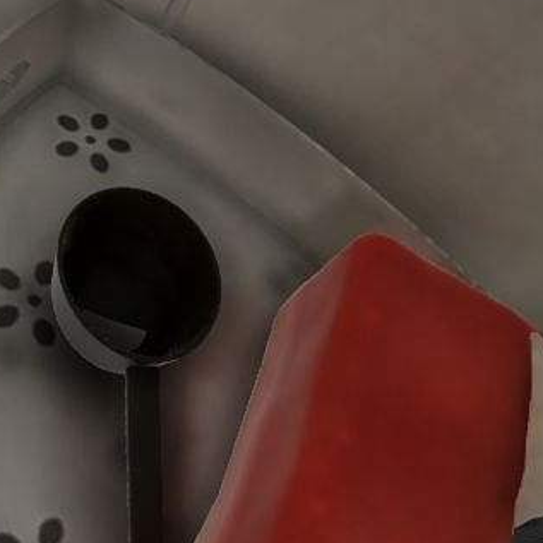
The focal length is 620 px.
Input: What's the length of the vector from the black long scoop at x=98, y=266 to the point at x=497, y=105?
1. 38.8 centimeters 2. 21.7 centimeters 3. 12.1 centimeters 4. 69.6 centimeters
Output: 3. 12.1 centimeters
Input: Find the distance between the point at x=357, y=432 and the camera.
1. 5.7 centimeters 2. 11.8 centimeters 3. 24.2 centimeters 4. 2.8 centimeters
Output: 2. 11.8 centimeters
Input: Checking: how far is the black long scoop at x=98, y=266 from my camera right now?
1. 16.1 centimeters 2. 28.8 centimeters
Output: 1. 16.1 centimeters
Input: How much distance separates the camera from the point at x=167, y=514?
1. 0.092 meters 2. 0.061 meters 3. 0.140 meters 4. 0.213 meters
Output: 3. 0.140 meters
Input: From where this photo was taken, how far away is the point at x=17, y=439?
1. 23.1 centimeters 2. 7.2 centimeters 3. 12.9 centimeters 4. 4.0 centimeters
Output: 3. 12.9 centimeters
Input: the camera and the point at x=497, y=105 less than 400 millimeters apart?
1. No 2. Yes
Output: 2. Yes
